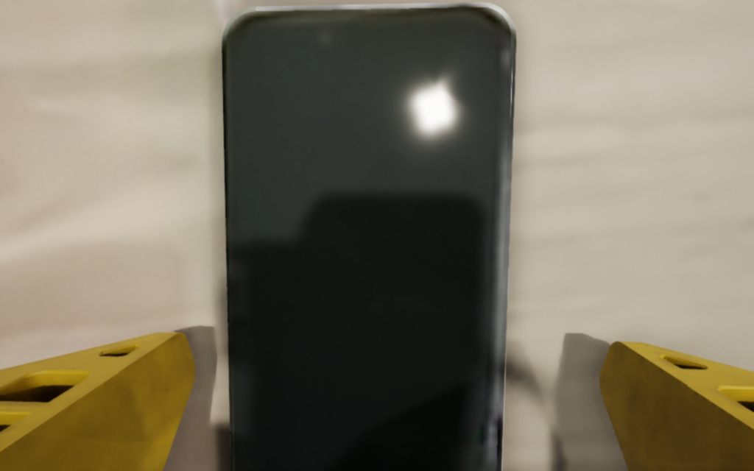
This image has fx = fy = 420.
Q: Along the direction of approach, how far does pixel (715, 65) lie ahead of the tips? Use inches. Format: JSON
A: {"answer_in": 1.8}
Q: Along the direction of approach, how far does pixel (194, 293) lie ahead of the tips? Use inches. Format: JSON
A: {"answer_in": 0.8}
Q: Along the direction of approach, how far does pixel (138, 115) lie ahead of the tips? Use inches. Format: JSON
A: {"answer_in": 1.6}
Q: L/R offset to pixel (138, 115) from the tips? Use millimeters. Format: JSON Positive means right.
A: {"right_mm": -69}
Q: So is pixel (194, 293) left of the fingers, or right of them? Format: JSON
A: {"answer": "left"}
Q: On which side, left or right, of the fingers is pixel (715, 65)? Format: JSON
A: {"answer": "right"}
